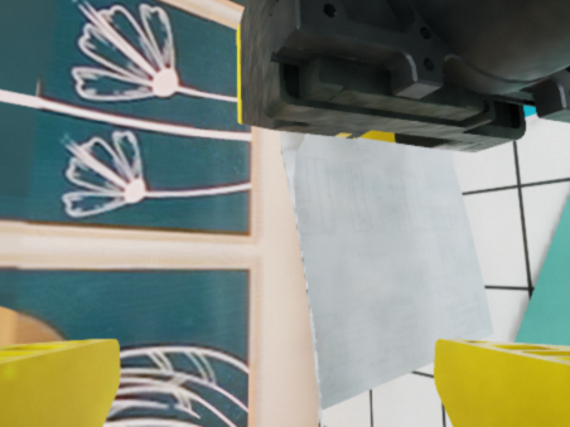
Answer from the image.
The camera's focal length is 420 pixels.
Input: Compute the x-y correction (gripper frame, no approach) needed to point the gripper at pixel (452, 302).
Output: Move the gripper 14.0 centimeters to the right and 6.2 centimeters down.
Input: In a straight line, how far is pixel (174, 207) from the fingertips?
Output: It measures 42.3 centimeters.
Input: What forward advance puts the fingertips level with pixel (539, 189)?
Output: Approximately 28.7 centimeters.
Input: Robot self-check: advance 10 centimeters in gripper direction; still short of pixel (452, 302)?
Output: Yes.
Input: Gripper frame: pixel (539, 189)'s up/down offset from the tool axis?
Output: Estimate: 1.8 centimeters up.
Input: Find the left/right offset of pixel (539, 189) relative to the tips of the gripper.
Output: It comes to 25.8 centimeters to the right.
